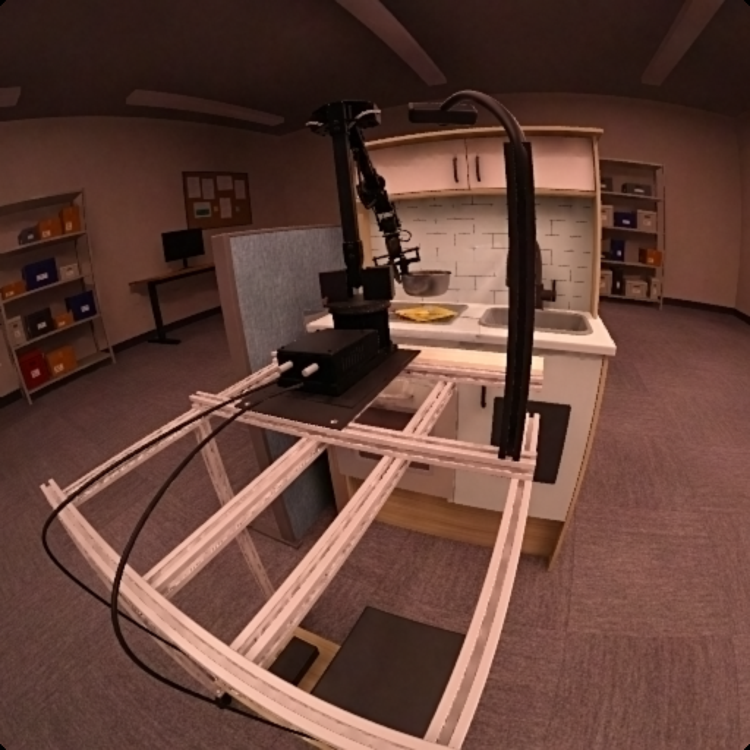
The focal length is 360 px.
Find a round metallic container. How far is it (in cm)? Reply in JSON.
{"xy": [427, 280], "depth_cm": 72.6}
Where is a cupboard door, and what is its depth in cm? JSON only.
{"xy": [447, 157], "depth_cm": 74.1}
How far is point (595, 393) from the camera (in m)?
0.608
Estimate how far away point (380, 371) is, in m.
0.503
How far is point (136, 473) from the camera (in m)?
1.340
